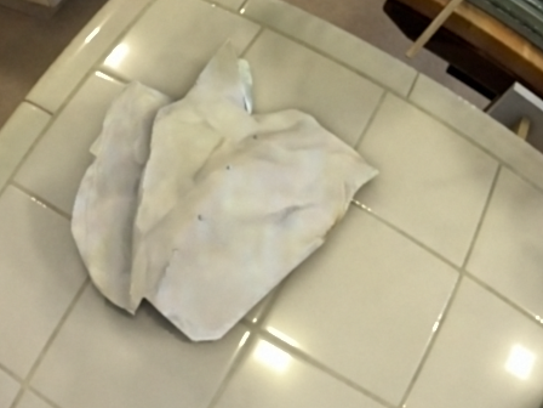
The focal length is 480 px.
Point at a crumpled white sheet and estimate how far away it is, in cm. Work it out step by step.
Position in the image: (270, 199)
Opposite edges: (106, 113), (287, 274)
Span in pixels = √((287 − 106)² + (274 − 113)²) = 242 px
Physical span ≈ 15.5 cm
Distance from the camera = focal length × physical span / span in pixels = 480 × 15.5 / 242 = 30.7 cm
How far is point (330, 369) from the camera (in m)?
0.300
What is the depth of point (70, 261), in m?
0.311
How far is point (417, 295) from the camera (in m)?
0.310
